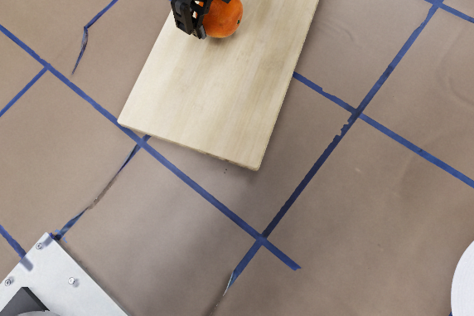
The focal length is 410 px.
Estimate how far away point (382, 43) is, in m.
0.660
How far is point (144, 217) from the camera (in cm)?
60.8
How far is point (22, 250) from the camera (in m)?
0.616
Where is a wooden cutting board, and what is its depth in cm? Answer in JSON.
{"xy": [187, 103], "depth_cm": 64.9}
